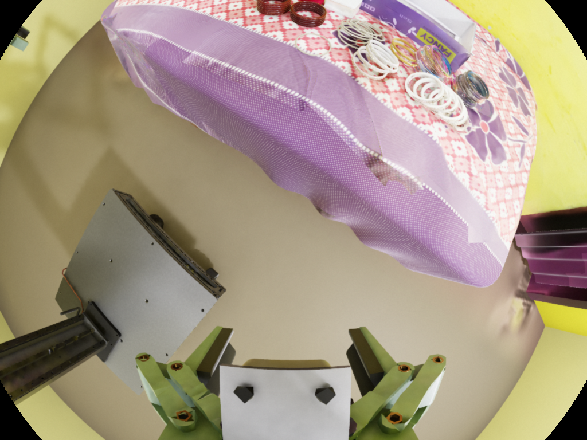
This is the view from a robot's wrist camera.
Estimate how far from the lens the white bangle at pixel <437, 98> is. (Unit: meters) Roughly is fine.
~0.29 m.
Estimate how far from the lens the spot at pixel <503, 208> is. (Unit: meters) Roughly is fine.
~0.32 m.
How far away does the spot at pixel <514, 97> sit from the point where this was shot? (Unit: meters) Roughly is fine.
~0.36 m.
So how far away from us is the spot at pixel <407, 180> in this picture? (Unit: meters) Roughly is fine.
~0.30 m.
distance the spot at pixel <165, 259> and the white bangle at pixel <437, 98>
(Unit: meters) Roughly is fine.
~0.77 m.
